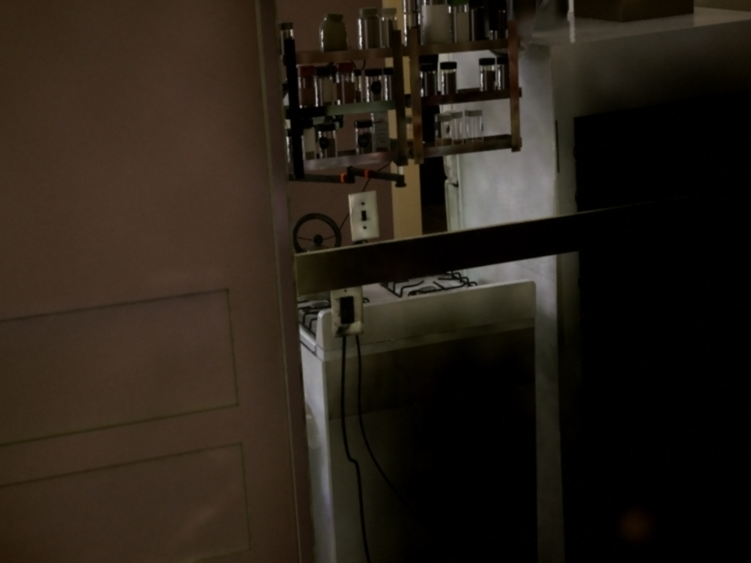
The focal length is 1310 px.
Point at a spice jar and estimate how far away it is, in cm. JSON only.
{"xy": [325, 144], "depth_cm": 319.5}
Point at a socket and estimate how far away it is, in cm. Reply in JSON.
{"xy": [352, 297], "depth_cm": 326.6}
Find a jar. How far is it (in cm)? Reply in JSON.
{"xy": [368, 13], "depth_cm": 315.1}
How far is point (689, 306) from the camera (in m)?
3.72
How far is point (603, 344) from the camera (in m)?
3.65
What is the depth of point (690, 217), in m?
3.57
